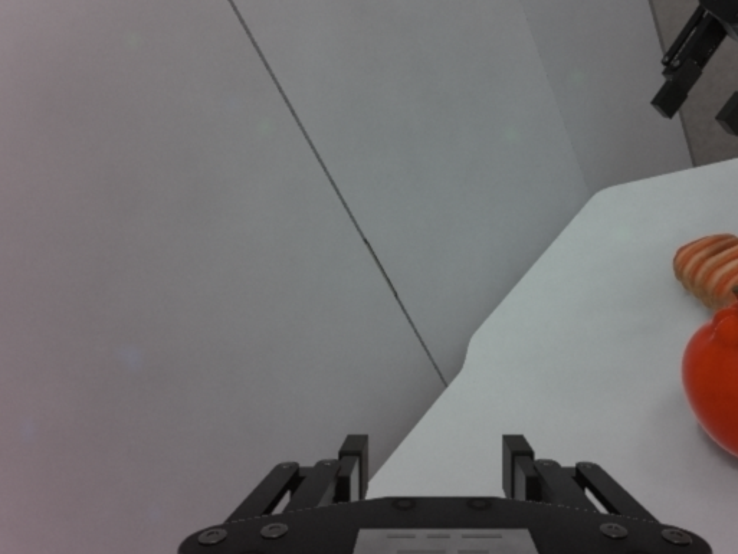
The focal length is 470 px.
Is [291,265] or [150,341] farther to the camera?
[291,265]

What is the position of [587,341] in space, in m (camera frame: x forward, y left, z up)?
(0.387, -0.189, -0.056)

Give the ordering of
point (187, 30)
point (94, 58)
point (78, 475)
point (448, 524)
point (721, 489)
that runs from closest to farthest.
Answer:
point (448, 524) → point (721, 489) → point (78, 475) → point (94, 58) → point (187, 30)

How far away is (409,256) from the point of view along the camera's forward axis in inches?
18.16

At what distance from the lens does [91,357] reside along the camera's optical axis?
0.306m

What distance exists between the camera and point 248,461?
355 millimetres

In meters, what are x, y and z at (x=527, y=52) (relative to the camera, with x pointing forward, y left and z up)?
(0.609, -0.210, 0.295)

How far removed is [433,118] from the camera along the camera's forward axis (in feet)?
1.627

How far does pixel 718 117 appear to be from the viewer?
0.237m

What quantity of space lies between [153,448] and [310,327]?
0.135 m

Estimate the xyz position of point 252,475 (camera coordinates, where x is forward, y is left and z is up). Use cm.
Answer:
(35.5, 8.3, -14.6)

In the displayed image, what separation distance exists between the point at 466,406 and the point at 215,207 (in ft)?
0.836

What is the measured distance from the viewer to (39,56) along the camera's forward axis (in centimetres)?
30.5

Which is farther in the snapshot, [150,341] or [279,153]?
[279,153]

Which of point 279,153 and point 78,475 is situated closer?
point 78,475

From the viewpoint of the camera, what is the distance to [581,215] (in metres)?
0.638

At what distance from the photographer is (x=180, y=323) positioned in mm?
336

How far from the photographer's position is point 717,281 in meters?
0.324

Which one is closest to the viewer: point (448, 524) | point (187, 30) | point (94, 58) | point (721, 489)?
point (448, 524)

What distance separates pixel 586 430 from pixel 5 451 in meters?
0.345

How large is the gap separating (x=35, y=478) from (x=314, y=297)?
20.4 centimetres

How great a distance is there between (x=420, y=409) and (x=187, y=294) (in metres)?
0.238
